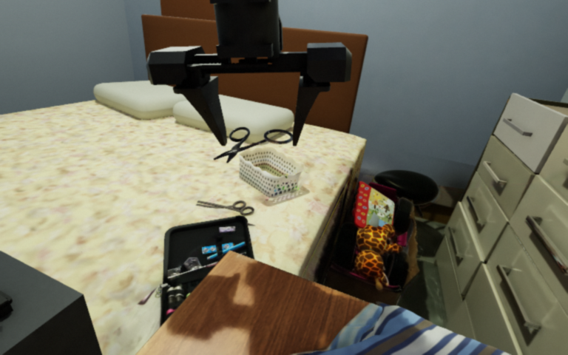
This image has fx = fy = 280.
### Camera-to-cream drawer at (478, 203) range (centimetres)? Use a full sentence.
The cream drawer at (478, 203) sits 121.5 cm from the camera.

### Camera-to-small metal scissors at (235, 149) range (centimetres)? Use a full sentence.
The small metal scissors at (235, 149) sit 29.5 cm from the camera.

### Camera-to-white perforated plastic basket at (266, 165) range (centimetres)? Use a full sentence.
The white perforated plastic basket at (266, 165) sits 97.8 cm from the camera.

### Camera-to-pixel (501, 226) range (centimetres)? Use a full sentence.
Pixel (501, 226) sits 97.0 cm from the camera.

### Camera-to-pixel (403, 97) range (centimetres)? Use a full sentence.
Pixel (403, 97) sits 176.6 cm from the camera.

### Camera-to-pixel (313, 267) range (centimetres)? Use a full sentence.
Pixel (313, 267) sits 76.3 cm from the camera.

